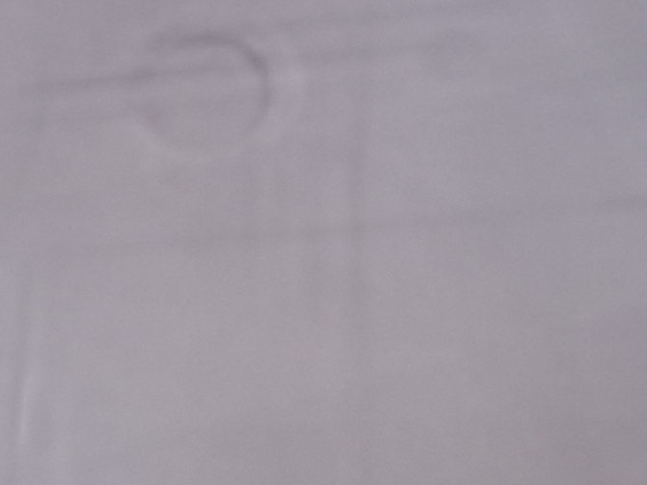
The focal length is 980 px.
The depth of the spot at pixel 161,29 is 18.0cm.
The spot at pixel 125,178 appears at a camera distance of 16.9cm.
The range from the camera to the spot at pixel 115,433 is 15.1cm.
From the viewpoint of this photo, the spot at pixel 41,354 is 15.8cm away.
The camera's distance to the spot at pixel 307,377 comes out to 15.1cm.
Along the camera's viewing axis, the spot at pixel 118,143 is 17.2cm out.
The depth of the spot at pixel 383,280 is 15.6cm.
